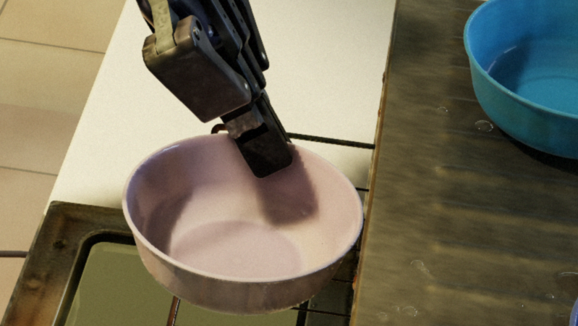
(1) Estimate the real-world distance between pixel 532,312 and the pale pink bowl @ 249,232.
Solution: 18.5 centimeters.
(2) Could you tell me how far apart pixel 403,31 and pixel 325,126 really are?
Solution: 37.1 centimeters.
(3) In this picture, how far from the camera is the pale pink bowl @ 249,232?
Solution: 87.9 centimeters.
